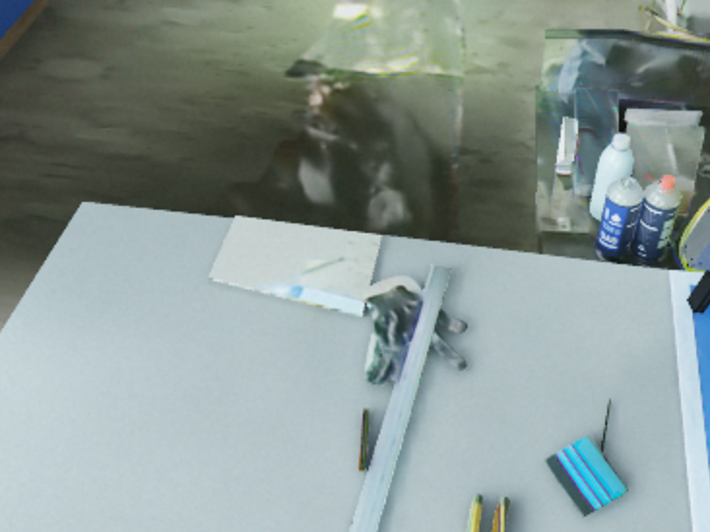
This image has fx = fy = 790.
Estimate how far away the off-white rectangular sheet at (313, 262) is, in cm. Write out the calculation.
Physical size ~ 26.1 cm
Opposite edges: (223, 241), (372, 276)
Apparent size = sqrt((372 - 223)**2 + (276 - 241)**2) = 153 px
Depth = focal length * physical size / apparent size = 790 * 26.1 / 153 = 134.8 cm
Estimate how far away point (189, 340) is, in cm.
120.0
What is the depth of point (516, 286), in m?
1.276
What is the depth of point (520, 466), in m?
1.078
